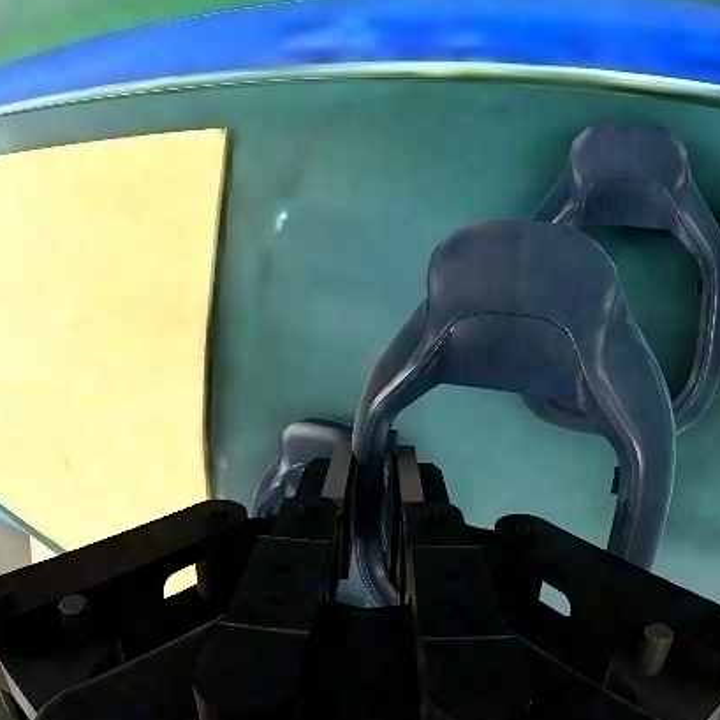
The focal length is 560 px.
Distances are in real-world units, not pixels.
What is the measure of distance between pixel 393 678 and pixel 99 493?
1.213 feet

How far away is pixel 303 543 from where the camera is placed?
91 millimetres

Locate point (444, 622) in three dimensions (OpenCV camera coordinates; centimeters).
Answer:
(1.1, 3.6, 7.1)

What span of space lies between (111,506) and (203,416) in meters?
0.132

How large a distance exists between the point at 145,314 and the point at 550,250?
261 millimetres

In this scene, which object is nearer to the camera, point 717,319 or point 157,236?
point 717,319

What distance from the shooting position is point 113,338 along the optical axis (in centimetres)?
33.4

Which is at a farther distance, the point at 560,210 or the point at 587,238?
the point at 560,210

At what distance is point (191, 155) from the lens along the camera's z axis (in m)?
0.280

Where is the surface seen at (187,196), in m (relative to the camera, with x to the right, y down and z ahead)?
(-0.095, -0.087, 0.286)

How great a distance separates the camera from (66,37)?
1.093 feet

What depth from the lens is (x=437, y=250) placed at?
0.131 meters

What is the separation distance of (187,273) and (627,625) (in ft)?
0.895

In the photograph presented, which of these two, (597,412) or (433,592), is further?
(597,412)

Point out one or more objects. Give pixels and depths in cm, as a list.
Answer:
- beige cardboard sheet (16, 263): 37.5 cm
- dark blue housing (602, 182): 17.8 cm

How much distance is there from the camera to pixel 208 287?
0.290 metres

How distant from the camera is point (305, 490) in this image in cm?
13.2

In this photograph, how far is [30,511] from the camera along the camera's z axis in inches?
17.22
